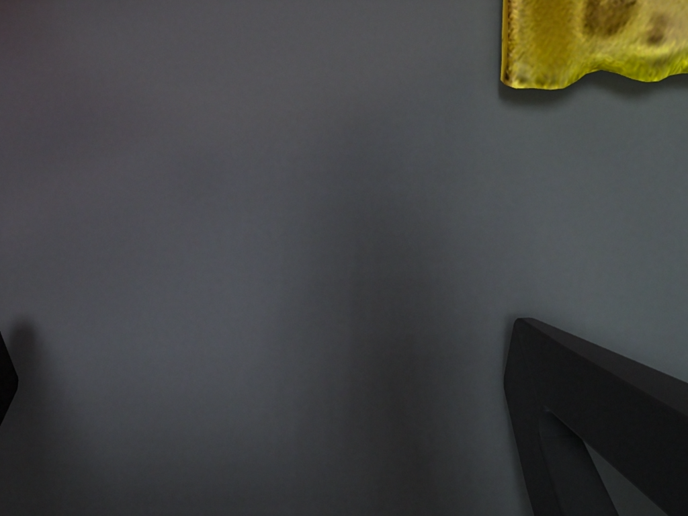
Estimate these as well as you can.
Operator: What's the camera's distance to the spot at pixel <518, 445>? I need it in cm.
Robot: 7.8 cm
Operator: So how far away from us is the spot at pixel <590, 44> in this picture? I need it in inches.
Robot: 3.4 in
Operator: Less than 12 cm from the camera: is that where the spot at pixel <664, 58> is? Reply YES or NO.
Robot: YES
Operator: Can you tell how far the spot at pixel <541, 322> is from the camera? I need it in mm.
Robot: 75 mm
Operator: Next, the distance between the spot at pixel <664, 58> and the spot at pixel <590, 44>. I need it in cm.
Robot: 1.3 cm
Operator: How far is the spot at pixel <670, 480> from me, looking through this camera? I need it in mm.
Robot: 43 mm
